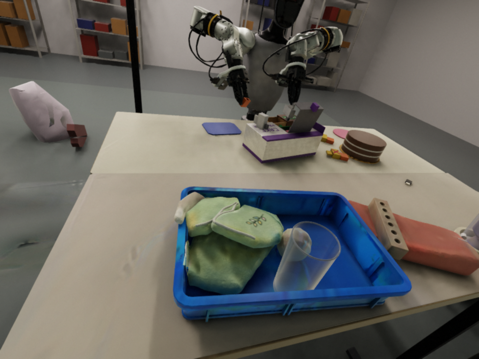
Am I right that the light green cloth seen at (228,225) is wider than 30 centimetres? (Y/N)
N
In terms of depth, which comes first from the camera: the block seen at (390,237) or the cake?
block
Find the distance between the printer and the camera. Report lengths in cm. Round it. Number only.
74
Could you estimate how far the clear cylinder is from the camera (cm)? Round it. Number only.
36
